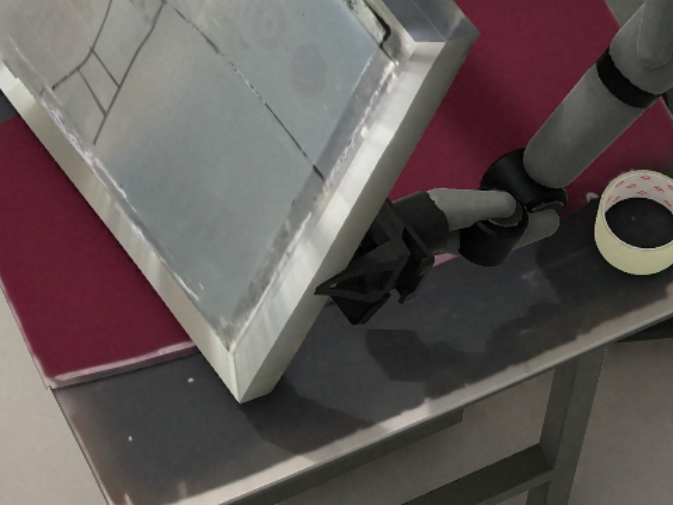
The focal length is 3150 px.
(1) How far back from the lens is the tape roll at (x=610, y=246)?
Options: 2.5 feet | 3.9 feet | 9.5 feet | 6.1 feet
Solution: 9.5 feet
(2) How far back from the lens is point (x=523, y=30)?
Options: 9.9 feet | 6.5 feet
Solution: 9.9 feet
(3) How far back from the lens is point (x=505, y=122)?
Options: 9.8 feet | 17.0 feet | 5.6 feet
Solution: 9.8 feet
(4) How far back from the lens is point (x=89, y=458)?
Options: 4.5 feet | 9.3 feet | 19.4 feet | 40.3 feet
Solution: 9.3 feet
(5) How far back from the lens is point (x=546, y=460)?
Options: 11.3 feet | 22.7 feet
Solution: 11.3 feet
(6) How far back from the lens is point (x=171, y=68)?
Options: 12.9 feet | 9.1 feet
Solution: 9.1 feet
